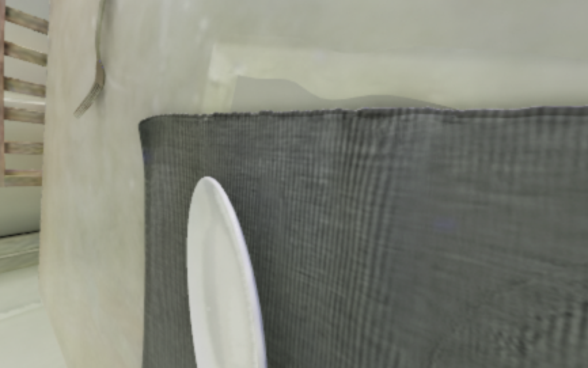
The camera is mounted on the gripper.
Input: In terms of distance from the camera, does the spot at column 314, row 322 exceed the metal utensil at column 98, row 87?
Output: No.
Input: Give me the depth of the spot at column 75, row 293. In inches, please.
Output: 16
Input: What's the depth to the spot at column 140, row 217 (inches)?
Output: 10
